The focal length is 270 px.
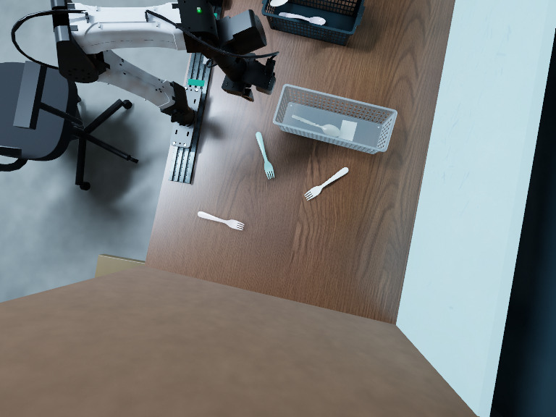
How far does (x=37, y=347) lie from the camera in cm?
38.3

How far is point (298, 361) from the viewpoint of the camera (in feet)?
1.596

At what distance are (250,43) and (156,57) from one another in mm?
1542

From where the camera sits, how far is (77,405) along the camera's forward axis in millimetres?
298

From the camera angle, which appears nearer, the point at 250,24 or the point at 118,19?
the point at 118,19

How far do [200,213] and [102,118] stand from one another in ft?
4.106

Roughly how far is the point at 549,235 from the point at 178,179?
99.4 cm

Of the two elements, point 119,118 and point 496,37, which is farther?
point 119,118

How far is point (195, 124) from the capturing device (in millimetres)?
897

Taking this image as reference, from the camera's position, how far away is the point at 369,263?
830mm

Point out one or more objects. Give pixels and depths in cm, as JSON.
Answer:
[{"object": "plastic fork", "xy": [344, 171], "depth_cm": 84.7}, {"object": "dark plastic container", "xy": [335, 30], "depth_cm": 79.9}, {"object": "white plastic spoon", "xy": [334, 132], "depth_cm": 84.8}, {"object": "translucent plastic container", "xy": [356, 127], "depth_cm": 85.4}]

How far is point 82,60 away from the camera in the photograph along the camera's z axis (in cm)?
48.8

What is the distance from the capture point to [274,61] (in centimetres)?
61.3

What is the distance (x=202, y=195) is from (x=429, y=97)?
31.26 inches

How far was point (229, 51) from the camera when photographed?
0.574 metres

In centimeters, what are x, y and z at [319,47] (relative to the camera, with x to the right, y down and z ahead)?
(13.8, -53.2, 88.1)

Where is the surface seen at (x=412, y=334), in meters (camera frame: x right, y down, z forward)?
(0.352, 0.329, 0.699)

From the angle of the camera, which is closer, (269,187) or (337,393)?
(337,393)
